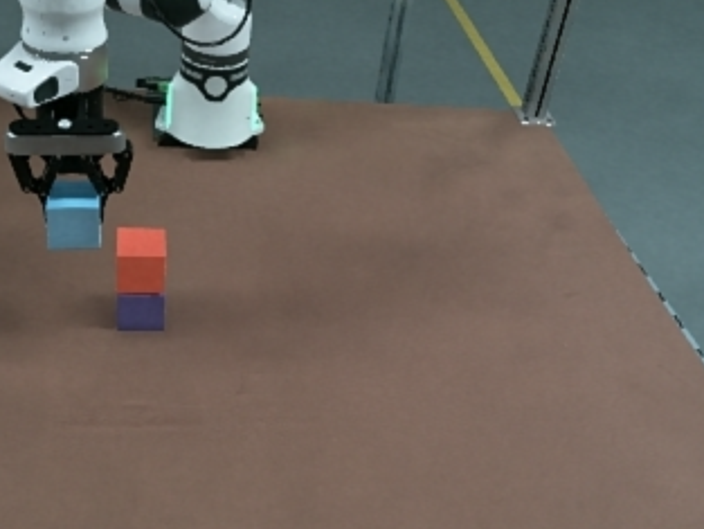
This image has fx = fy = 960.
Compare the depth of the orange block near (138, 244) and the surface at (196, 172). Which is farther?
surface at (196, 172)
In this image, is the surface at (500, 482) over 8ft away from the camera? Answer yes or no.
no
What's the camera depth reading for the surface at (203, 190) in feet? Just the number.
5.0
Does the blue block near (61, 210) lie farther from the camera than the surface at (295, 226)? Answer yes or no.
no
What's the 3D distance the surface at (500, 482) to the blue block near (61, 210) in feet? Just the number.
1.9
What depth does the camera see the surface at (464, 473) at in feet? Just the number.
3.7
